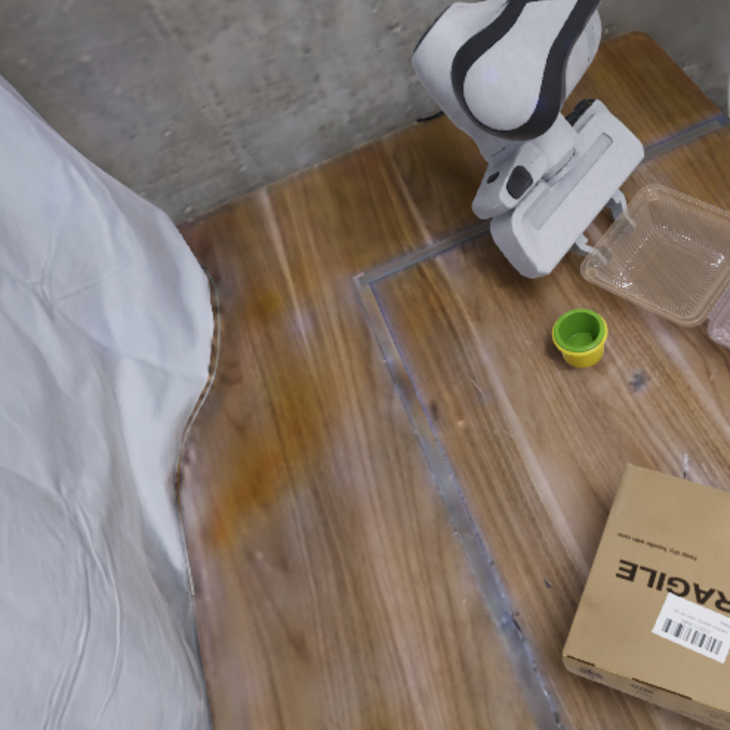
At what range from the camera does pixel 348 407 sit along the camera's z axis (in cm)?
87.2

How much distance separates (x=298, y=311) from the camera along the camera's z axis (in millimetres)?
966

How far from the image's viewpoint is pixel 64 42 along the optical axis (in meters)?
0.91

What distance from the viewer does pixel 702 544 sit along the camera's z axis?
0.59m

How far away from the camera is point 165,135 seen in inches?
40.08

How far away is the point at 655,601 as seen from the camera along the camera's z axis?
0.58 metres

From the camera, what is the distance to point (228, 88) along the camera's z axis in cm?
98.7

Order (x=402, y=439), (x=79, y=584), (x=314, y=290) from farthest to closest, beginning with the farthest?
(x=314, y=290), (x=402, y=439), (x=79, y=584)

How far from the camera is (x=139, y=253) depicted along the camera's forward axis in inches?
36.80

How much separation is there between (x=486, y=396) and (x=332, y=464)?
0.553 feet

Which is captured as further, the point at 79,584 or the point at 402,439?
the point at 402,439

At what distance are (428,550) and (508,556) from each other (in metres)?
0.07

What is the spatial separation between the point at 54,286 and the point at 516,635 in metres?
0.54

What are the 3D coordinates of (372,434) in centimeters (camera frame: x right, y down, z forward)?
(1.3, 6.9, 84.6)

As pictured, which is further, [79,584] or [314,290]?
[314,290]

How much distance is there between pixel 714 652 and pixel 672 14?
2.818ft

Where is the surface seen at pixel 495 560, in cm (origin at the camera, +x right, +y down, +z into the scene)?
(12.0, 17.3, 73.4)
